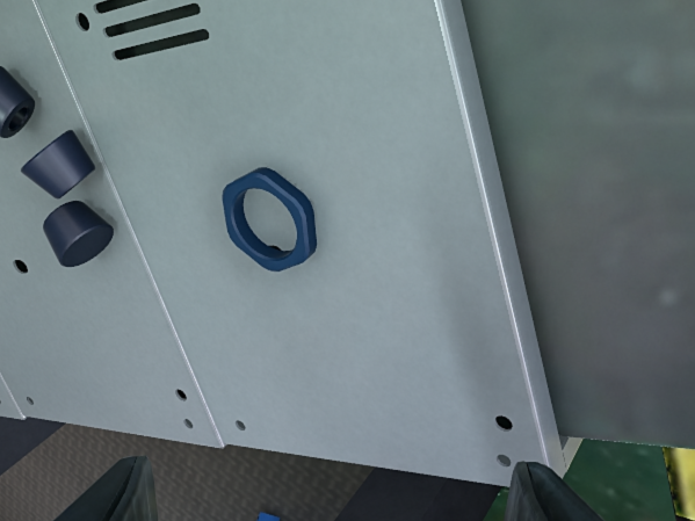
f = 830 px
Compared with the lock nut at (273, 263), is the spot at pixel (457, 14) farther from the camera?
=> no
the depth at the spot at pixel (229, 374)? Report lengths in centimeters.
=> approximately 25.3cm
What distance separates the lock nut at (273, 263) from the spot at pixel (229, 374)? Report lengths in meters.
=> approximately 0.056m
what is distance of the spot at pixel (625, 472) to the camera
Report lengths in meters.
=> approximately 1.187m
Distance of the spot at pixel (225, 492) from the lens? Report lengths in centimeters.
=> approximately 178.7cm
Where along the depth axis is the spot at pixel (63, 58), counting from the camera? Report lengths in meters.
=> approximately 0.225m
